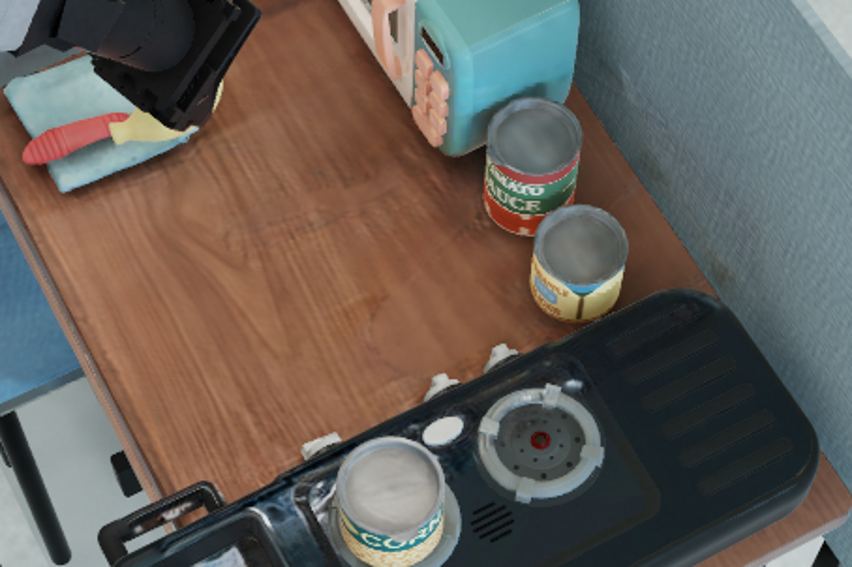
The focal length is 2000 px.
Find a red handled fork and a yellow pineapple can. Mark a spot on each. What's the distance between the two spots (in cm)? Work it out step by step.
Red handled fork: at (34, 153), depth ≈ 143.0 cm
Yellow pineapple can: at (552, 297), depth ≈ 138.9 cm
Difference in the image plane ≈ 38.4 cm
Depth difference = 143.0 - 138.9 = 4.1 cm
Straight-line distance = sqrt(difference in the image plane^2 + depth difference^2) = sqrt(38.4^2 + 4.1^2) = 38.6 cm
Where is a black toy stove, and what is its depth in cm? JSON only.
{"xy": [676, 391], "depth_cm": 134.0}
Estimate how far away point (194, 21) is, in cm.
131.9
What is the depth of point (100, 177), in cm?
143.8
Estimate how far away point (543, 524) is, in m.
1.296
